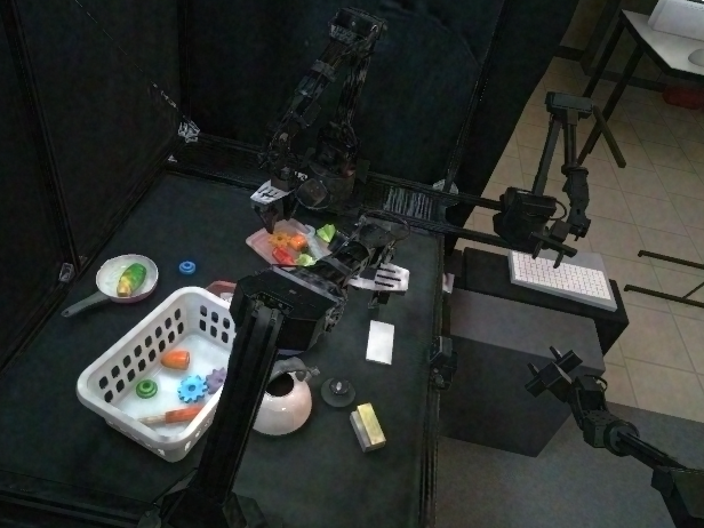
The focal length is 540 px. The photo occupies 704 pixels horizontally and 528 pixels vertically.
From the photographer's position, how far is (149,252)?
1.184 m

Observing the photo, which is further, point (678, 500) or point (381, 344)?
point (381, 344)

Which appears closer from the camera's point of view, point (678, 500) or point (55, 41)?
point (678, 500)

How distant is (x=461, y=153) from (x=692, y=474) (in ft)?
3.326

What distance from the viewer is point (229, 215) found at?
1.320 m

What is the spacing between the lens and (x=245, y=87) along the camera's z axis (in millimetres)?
1439

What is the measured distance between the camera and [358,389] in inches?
39.87

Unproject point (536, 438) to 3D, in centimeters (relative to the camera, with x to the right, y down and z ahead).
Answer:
(59.8, 56.5, 175.6)

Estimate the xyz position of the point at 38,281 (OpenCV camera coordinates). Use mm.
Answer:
(-574, 32, 996)

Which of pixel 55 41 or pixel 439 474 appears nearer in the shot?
pixel 55 41

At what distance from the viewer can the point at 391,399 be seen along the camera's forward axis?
1.008 metres

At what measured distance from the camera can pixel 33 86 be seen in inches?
32.23

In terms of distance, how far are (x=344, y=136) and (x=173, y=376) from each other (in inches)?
26.84

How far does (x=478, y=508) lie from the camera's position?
1673 mm

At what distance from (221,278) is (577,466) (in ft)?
4.616

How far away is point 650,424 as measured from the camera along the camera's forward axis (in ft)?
6.624

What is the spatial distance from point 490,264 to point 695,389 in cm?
115.5
